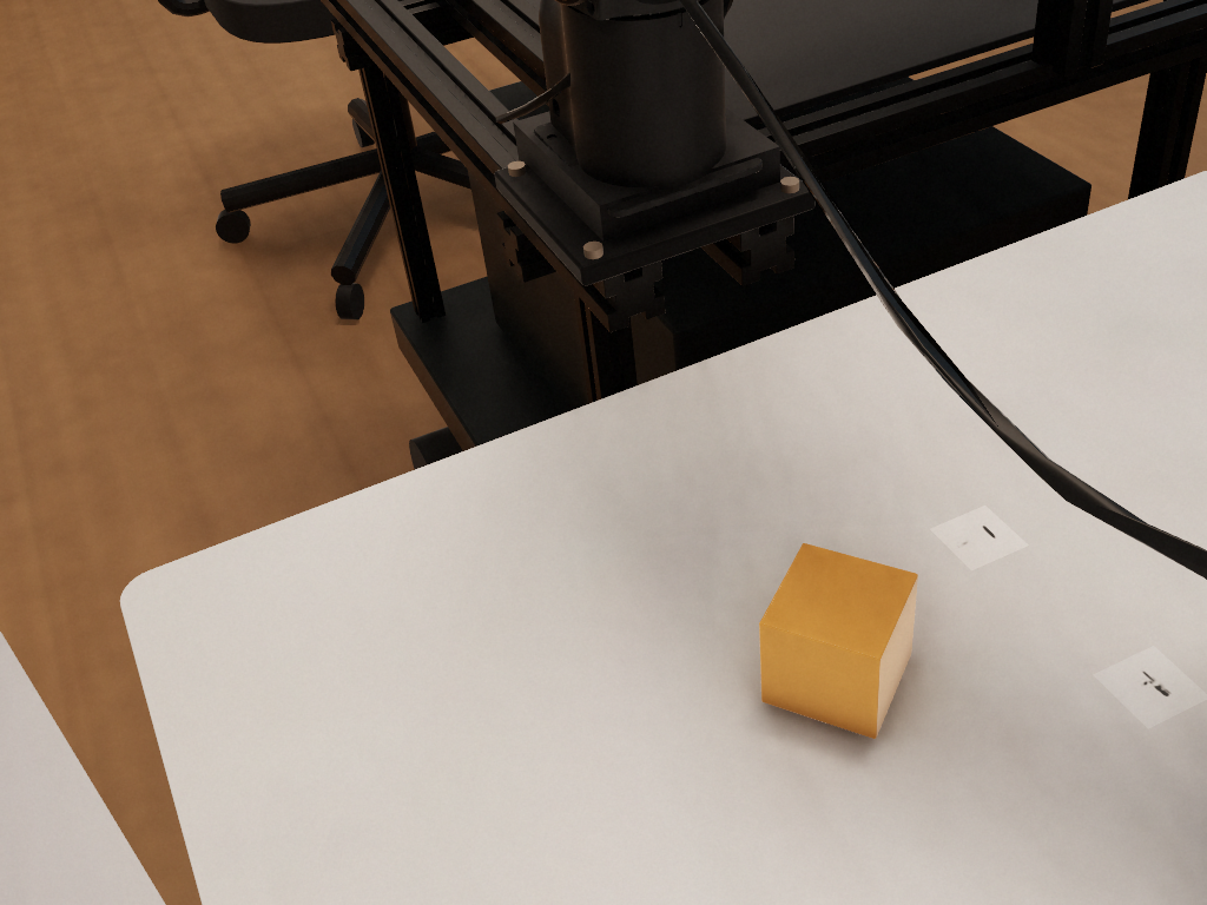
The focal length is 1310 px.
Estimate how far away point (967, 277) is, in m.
0.62
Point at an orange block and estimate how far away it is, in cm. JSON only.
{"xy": [843, 666], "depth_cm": 41.1}
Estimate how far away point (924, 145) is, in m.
0.79
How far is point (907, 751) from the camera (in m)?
0.42
